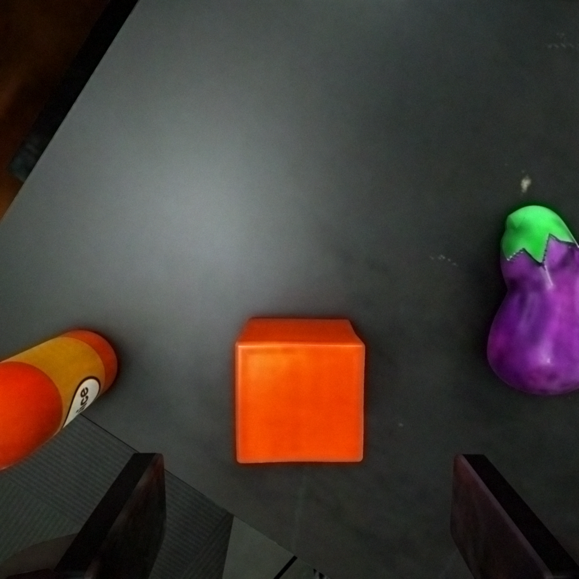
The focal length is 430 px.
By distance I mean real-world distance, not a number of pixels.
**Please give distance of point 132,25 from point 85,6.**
My estimate is 35.4in.

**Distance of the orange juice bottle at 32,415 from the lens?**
The orange juice bottle at 32,415 sits about 5.4in away.

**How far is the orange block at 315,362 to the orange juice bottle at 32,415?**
The distance is about 3.7in.

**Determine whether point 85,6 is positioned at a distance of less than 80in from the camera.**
yes

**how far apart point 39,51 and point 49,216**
36.3in or so.

